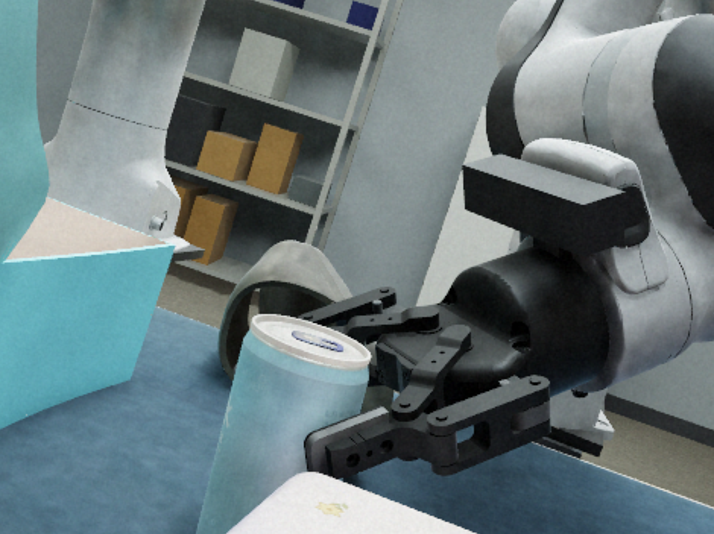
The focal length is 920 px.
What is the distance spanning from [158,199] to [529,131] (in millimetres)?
567

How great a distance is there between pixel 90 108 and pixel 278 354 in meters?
0.654

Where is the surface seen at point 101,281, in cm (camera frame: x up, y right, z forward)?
(-0.8, -14.7, 52.5)

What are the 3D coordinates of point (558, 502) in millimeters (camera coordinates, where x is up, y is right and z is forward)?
(-168, 143, 664)

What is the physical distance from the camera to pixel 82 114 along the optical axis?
3.098 ft

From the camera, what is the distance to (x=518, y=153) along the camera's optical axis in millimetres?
558

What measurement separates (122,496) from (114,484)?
12 millimetres

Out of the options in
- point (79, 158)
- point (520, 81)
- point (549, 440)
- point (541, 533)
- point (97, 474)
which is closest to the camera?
point (97, 474)

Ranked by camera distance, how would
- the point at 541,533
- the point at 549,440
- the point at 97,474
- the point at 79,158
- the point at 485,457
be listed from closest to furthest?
the point at 485,457, the point at 97,474, the point at 541,533, the point at 549,440, the point at 79,158

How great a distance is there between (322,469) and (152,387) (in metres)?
0.274

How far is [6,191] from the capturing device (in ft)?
1.313

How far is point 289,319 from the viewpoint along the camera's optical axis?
0.427m

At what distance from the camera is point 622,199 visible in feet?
1.367

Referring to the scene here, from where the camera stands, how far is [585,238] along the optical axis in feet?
1.354

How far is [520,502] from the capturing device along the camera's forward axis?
2.094 ft

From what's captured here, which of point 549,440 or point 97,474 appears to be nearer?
point 97,474

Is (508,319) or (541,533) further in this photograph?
(541,533)

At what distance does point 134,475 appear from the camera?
487 mm

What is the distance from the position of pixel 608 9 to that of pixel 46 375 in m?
0.407

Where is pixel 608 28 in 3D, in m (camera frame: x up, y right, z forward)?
(0.152, 0.159, 0.583)

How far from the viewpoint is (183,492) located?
19.17 inches

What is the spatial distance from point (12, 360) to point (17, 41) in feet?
0.583

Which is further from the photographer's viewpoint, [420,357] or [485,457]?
[420,357]
